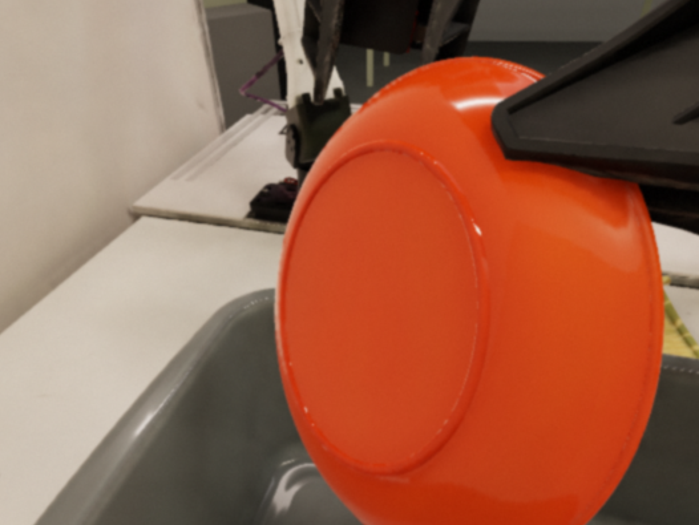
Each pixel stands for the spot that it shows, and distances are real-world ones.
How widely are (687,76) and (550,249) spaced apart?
0.146 ft

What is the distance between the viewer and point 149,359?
0.485m

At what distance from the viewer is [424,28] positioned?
286mm

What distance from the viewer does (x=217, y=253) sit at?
640 millimetres

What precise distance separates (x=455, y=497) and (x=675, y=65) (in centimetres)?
10.7

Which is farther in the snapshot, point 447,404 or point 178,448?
point 178,448

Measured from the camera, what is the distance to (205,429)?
28.9 cm

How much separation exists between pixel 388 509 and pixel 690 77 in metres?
0.125

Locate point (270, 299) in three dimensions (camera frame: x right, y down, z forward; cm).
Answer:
(-5.3, 2.5, 32.3)

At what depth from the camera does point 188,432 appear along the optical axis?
27.2 centimetres

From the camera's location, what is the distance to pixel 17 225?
56.8 cm

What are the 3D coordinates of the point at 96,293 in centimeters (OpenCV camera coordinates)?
(-30.6, 3.7, 57.7)

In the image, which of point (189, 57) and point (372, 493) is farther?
point (189, 57)

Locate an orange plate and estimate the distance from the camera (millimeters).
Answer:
(514, 298), 107 millimeters

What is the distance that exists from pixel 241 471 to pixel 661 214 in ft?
1.013

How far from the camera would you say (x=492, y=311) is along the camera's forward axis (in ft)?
0.362

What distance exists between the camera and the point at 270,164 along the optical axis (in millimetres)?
848

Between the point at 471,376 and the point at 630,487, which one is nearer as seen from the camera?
the point at 471,376
